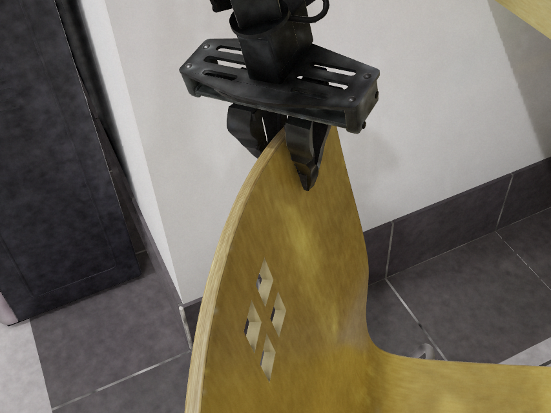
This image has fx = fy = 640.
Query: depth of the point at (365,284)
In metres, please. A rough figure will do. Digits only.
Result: 0.7
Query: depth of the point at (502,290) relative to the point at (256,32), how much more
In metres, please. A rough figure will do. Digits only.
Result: 1.0
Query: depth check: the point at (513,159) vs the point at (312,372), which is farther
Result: point at (513,159)
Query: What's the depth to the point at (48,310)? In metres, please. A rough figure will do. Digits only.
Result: 1.4
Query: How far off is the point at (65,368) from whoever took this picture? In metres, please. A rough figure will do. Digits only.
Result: 1.3
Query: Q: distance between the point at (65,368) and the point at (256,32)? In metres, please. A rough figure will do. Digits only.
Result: 1.1
